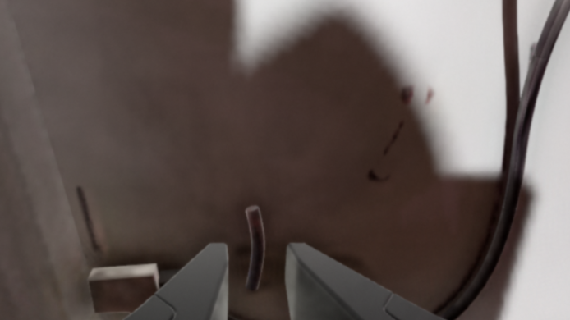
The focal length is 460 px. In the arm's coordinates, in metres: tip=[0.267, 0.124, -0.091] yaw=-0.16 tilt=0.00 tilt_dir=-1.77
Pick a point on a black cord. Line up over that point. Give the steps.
Black cord: pixel (519, 137)
Going straight down, the gripper lands at: (253, 254)
Error right in the image ≈ 0.062 m
Error up in the image ≈ 0.030 m
Image right, in the arm's axes = (cos(yaw), sin(yaw)) = (cos(-0.16), sin(-0.16)) = (0.987, -0.159)
Image up, in the arm's axes = (-sin(yaw), cos(yaw)) = (0.159, 0.987)
Move = error right * image right + error up * image up = 0.062 * (0.987, -0.159) + 0.030 * (0.159, 0.987) = (0.066, 0.020) m
Target = tip + move = (0.267, 0.124) + (0.066, 0.020) = (0.333, 0.144) m
Length of the move = sqrt(0.066^2 + 0.020^2) = 0.069 m
Lined up before moving (within 0.02 m)? 0.069 >= 0.02, so no
